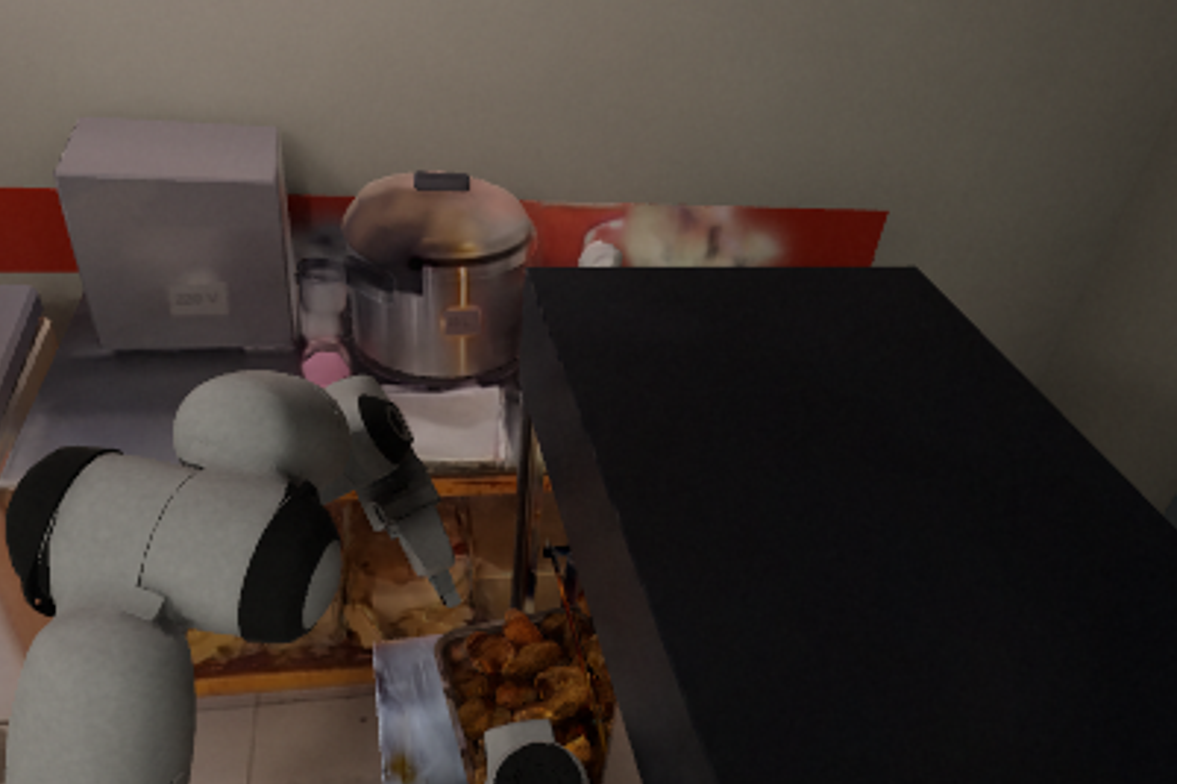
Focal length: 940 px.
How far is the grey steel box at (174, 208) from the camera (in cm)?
190.5
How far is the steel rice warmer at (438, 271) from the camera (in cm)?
189.3
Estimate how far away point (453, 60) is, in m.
2.050
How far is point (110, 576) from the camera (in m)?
0.613
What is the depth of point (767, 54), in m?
2.232
